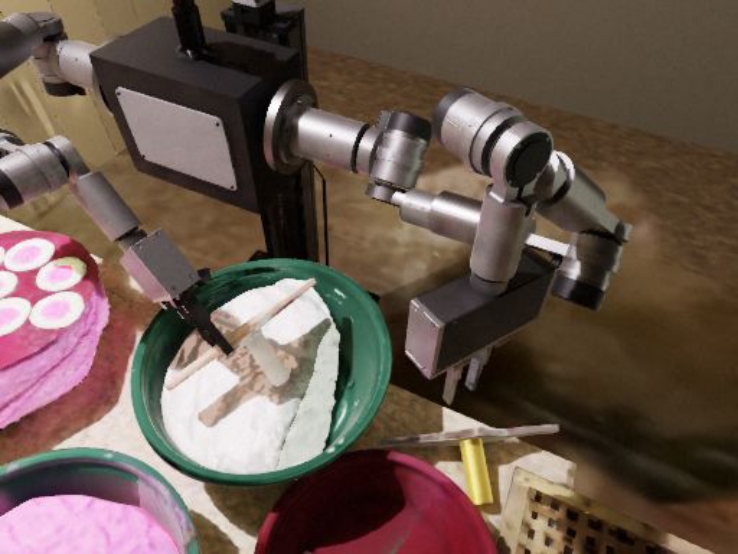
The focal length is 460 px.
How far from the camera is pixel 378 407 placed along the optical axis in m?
0.640

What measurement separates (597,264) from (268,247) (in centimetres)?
99.7

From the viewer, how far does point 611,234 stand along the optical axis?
21.75 inches

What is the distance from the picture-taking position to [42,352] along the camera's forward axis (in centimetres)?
75.0

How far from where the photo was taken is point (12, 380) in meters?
0.717

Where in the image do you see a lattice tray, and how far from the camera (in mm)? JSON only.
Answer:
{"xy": [516, 498], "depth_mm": 690}

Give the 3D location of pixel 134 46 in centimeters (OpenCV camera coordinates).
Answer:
(-38.8, -38.1, 76.0)

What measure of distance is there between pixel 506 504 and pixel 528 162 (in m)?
0.545

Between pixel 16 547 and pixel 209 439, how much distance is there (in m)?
0.244

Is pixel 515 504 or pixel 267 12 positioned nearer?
pixel 515 504

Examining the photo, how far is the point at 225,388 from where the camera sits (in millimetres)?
697

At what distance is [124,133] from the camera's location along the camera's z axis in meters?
0.842

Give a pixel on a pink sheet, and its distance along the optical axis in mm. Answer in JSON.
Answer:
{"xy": [10, 377], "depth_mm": 720}

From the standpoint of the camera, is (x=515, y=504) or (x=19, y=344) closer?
(x=515, y=504)

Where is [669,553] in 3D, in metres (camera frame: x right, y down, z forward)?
(0.434, 0.398, 0.663)

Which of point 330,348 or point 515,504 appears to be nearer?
point 515,504

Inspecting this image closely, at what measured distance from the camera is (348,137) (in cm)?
71.5

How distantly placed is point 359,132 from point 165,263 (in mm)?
353

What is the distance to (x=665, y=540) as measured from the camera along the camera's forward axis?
66.2 cm
